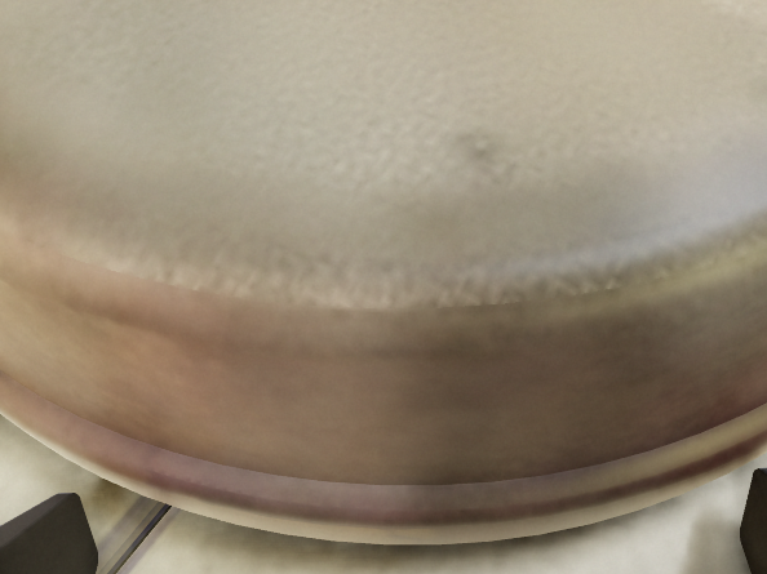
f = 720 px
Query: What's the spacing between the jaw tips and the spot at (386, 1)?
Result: About 7.3 centimetres.
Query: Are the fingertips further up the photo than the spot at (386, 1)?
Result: No.
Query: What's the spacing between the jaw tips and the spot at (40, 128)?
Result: About 7.3 centimetres.
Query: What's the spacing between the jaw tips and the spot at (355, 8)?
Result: About 7.3 centimetres.
